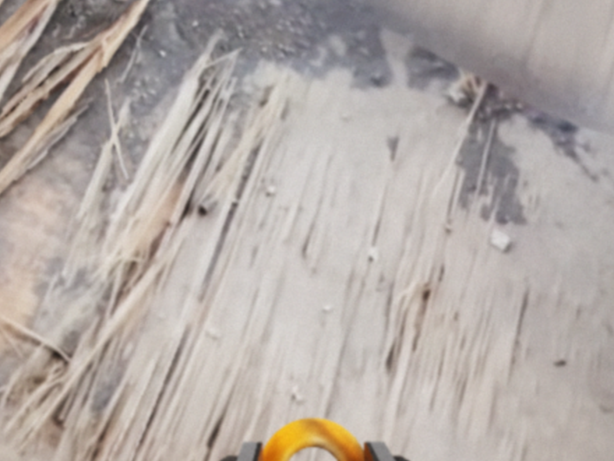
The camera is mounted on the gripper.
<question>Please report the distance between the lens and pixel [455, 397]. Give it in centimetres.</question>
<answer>Approximately 32.4 cm</answer>
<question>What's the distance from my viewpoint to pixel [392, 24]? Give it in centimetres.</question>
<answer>Approximately 40.9 cm</answer>
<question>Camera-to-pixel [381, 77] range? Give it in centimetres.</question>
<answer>Approximately 39.6 cm</answer>
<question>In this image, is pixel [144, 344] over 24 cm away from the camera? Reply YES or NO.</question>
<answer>YES</answer>
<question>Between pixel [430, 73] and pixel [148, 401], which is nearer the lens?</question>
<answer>Pixel [148, 401]</answer>
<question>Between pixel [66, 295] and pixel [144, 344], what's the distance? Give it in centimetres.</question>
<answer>Approximately 6.3 cm</answer>
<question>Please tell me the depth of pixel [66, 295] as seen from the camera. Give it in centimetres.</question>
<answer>Approximately 35.2 cm</answer>
